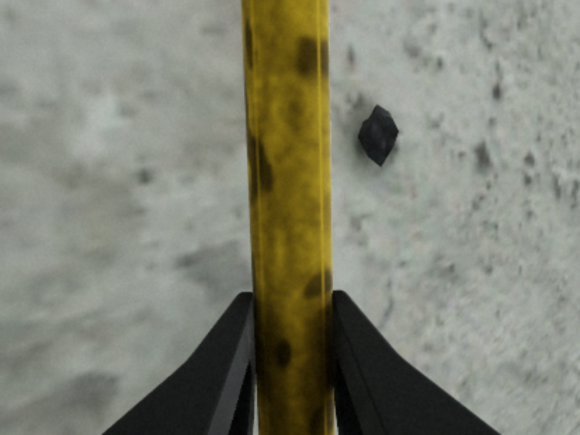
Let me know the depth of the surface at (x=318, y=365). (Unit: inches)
4.2 inches
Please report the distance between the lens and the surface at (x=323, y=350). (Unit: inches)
4.2 inches
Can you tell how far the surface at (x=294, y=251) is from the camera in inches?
4.0 inches
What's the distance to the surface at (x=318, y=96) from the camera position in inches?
3.9 inches
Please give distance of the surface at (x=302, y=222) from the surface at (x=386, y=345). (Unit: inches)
1.2 inches
